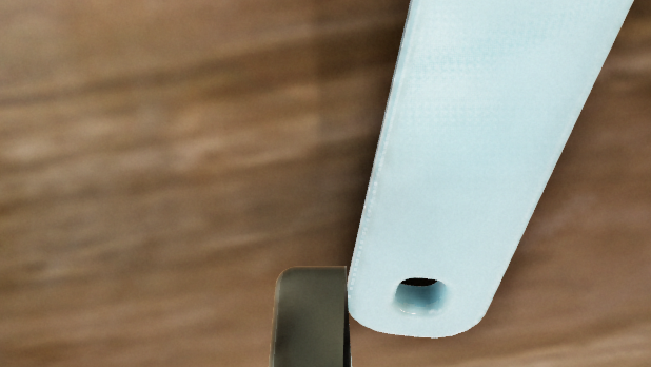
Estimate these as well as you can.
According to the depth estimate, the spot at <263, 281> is 16.8 cm from the camera.
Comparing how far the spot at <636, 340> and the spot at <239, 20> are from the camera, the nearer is the spot at <239, 20>.
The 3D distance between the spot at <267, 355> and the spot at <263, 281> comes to 1.5 cm.
